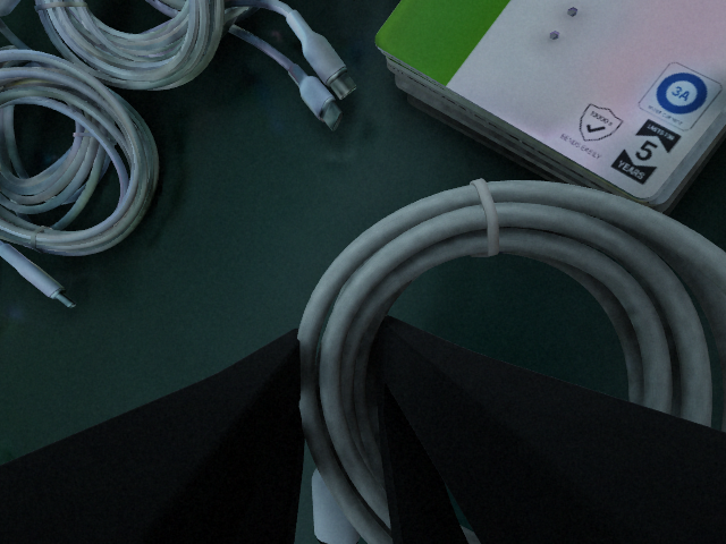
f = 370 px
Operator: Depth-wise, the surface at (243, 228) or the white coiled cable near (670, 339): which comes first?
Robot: white coiled cable near (670, 339)
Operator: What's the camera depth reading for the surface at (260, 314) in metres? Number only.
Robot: 0.149
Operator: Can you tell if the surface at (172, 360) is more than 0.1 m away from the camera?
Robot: yep
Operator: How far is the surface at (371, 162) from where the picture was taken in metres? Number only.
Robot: 0.148
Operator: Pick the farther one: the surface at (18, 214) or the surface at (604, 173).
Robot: surface at (18, 214)
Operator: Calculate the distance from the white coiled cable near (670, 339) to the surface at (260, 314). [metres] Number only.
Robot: 0.125
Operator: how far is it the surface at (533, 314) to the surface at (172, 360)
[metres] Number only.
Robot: 0.144
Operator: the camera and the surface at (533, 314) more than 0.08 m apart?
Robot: yep
